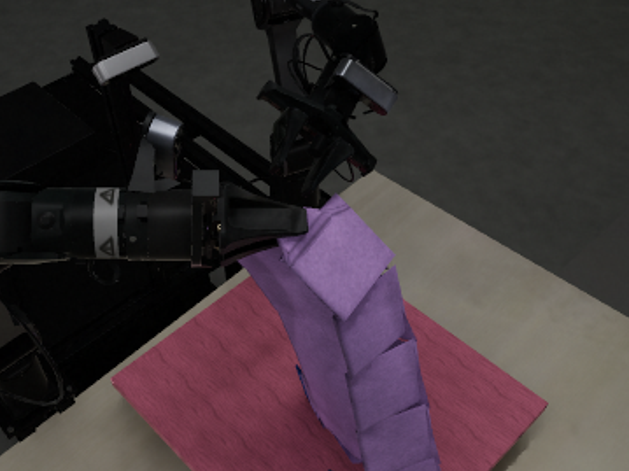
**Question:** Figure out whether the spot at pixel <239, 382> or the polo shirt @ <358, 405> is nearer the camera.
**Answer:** Should be the polo shirt @ <358, 405>.

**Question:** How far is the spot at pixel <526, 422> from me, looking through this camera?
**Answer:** It's roughly 1001 mm from the lens.

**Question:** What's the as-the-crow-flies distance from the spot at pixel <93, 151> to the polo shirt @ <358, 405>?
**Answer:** It's about 1028 mm.

